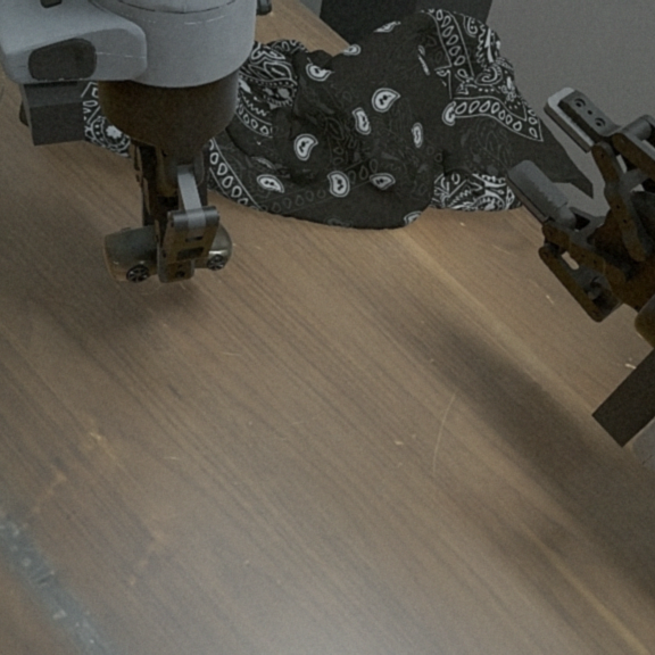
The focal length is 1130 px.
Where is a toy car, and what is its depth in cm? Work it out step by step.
Location: (137, 265)
Endpoints: (128, 227), (132, 281)
Apparent size = √((132 − 128)² + (281 − 227)²) = 54 px
Real size ≈ 3.5 cm
Depth = focal length × real size / apparent size = 1130 × 3.5 / 54 = 73.2 cm
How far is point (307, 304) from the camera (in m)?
0.796
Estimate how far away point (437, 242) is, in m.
0.858
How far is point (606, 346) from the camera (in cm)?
82.9
